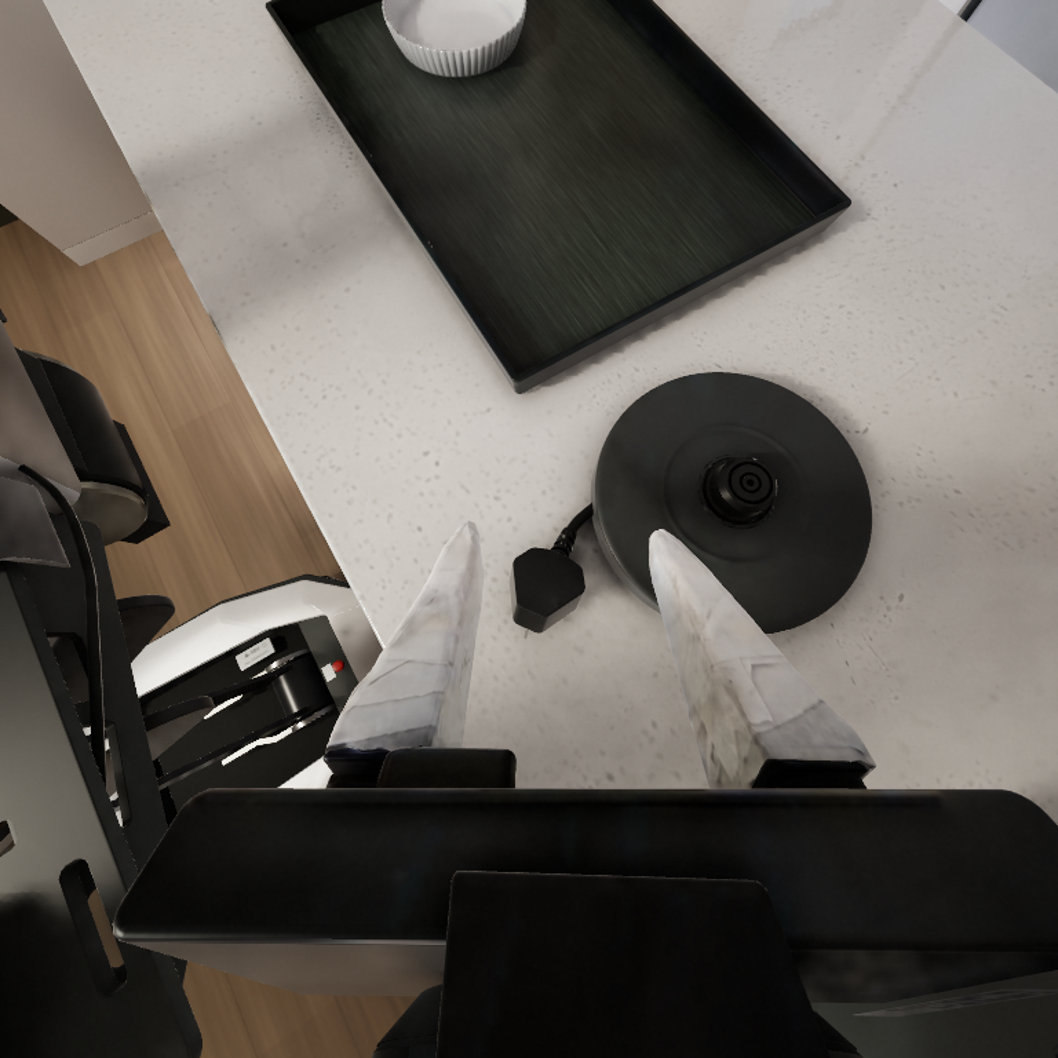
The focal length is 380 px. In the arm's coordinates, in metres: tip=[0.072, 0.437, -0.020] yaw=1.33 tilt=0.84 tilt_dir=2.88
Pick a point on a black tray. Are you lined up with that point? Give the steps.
Black tray: pixel (569, 251)
Going straight down, the gripper lands at: (554, 557)
Gap right in the picture ≈ 0.015 m
Gap up in the picture ≈ 0.199 m
Picture right, in the arm's axes = (cos(yaw), sin(yaw)) = (cos(1.33), sin(1.33)) = (0.238, 0.971)
Picture up, in the arm's axes = (-sin(yaw), cos(yaw)) = (-0.971, 0.238)
Move = gap right × picture right + gap up × picture up = 0.015 × (0.238, 0.971) + 0.199 × (-0.971, 0.238) = (-0.190, 0.062) m
Target = tip + move = (0.072, 0.437) + (-0.190, 0.062) = (-0.118, 0.499) m
Distance to move = √((-0.190)² + 0.062²) = 0.200 m
Lined up (within 0.02 m)? 0.200 ≥ 0.02, so no
